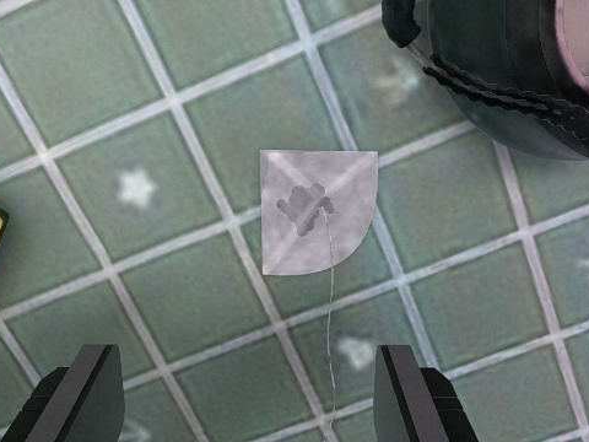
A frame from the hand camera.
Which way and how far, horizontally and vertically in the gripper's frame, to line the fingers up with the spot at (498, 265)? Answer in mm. Shift 89 millimetres to the right and 11 millimetres down.
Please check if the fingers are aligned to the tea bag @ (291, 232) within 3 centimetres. Yes.
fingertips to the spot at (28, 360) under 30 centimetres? Yes.
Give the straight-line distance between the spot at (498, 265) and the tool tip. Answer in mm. I estimate 129 millimetres.
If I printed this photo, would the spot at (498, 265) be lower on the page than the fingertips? No.
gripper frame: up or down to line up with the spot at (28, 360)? You'd move down.
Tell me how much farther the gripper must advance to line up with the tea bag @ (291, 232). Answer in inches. Something like 3.2 inches.
